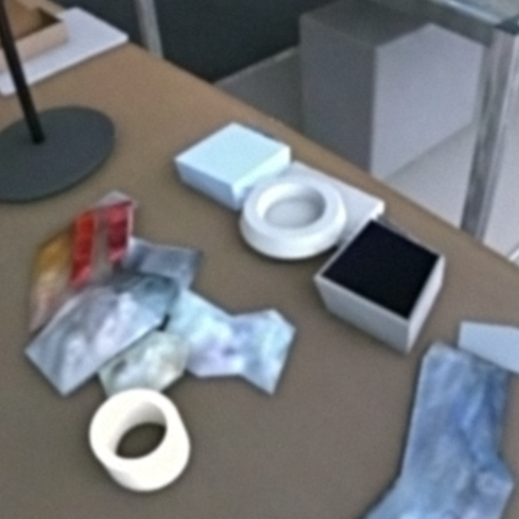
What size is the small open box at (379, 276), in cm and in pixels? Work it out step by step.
Real size ≈ 9.9 cm
Endpoints: (338, 252), (430, 306)
Apparent size = √((430 − 338)² + (306 − 252)²) = 107 px
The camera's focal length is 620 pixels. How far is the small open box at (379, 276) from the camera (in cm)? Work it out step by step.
Depth = focal length × real size / apparent size = 620 × 9.9 / 107 = 57.4 cm
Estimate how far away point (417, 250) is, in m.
0.574
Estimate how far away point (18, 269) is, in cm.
61.4
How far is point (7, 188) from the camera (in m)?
0.685
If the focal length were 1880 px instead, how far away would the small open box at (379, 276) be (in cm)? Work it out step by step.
Depth = focal length × real size / apparent size = 1880 × 9.9 / 107 = 173.9 cm
